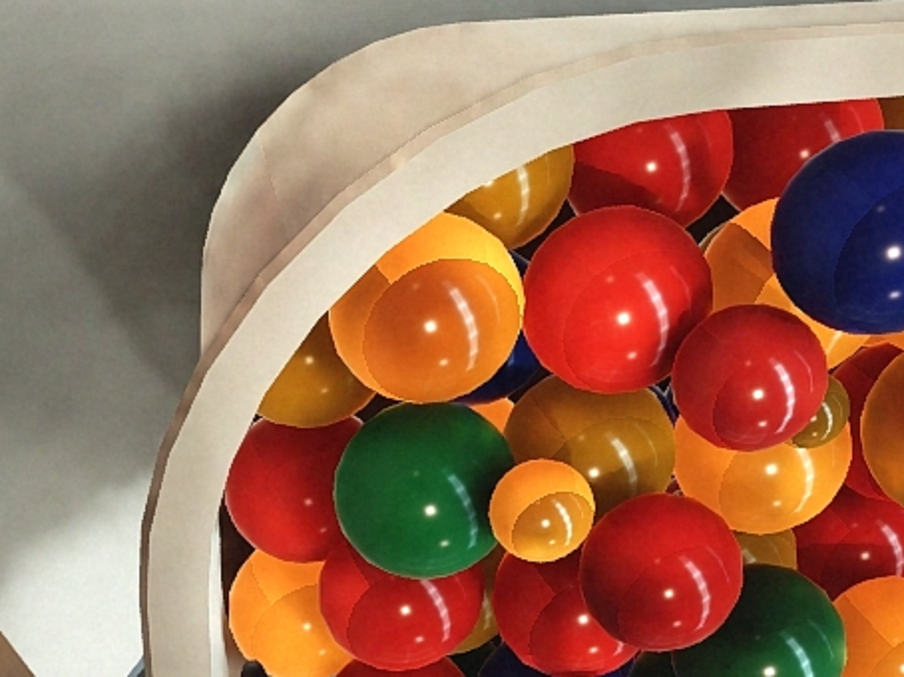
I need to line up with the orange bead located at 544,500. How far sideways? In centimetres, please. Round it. right by 3 cm
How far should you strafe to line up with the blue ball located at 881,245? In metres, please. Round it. right by 0.05 m
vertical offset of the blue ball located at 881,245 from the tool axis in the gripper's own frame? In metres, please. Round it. up by 0.04 m
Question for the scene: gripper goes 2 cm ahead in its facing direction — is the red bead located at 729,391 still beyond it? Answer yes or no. no
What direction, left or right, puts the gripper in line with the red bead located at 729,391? right
